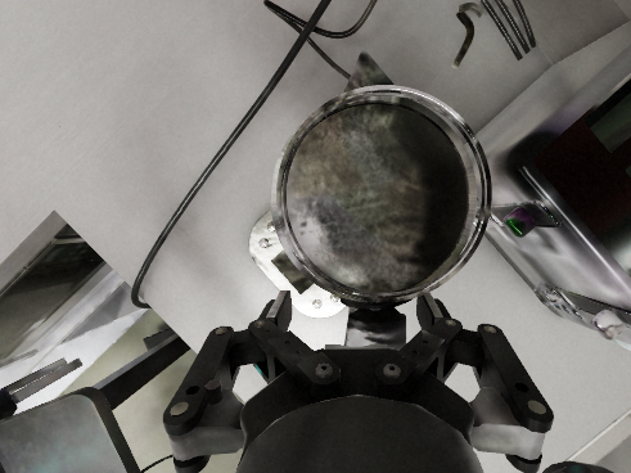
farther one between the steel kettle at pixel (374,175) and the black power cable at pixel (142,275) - the black power cable
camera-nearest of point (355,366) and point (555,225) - point (355,366)
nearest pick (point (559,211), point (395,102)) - point (395,102)
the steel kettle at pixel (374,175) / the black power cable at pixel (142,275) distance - 37.0 cm
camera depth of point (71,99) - 45.2 cm
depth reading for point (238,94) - 41.8 cm
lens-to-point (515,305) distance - 37.9 cm
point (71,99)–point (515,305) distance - 67.8 cm
